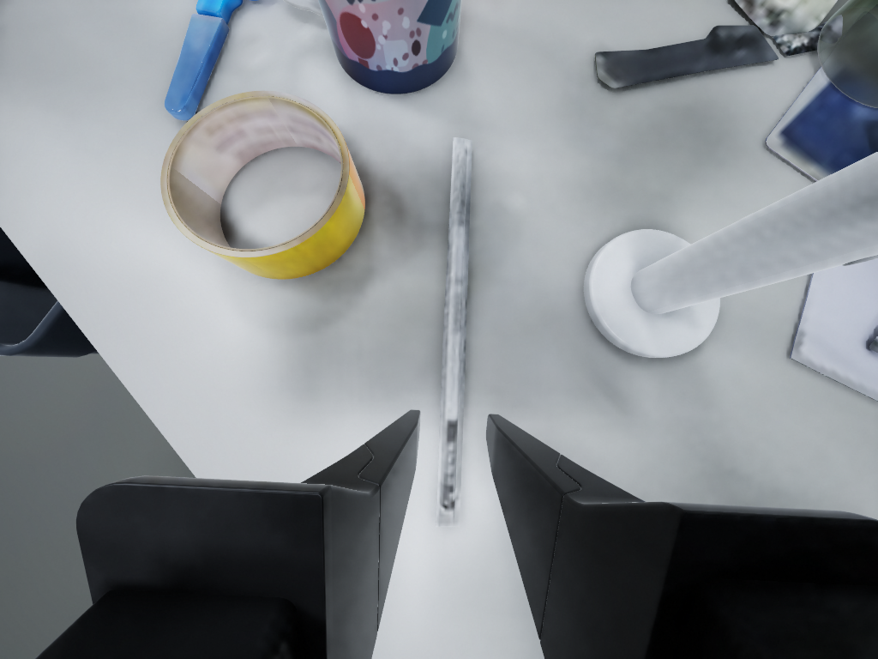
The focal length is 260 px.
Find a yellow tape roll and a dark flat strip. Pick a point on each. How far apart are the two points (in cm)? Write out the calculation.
Yellow tape roll: pixel (238, 127), depth ≈ 13.8 cm
Dark flat strip: pixel (688, 56), depth ≈ 16.8 cm
Difference in the image plane ≈ 27.8 cm
Depth difference = 16.8 − 13.8 = 3.0 cm
Total distance = √(difference in the image plane² + depth difference²) = √(27.8² + 3.0²) = 28.0 cm
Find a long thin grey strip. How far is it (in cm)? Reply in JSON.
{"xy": [450, 480], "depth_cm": 12.7}
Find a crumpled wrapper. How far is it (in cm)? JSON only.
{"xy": [794, 40], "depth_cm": 17.1}
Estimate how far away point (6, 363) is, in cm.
95.3
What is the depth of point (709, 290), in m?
0.106
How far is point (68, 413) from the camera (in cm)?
93.3
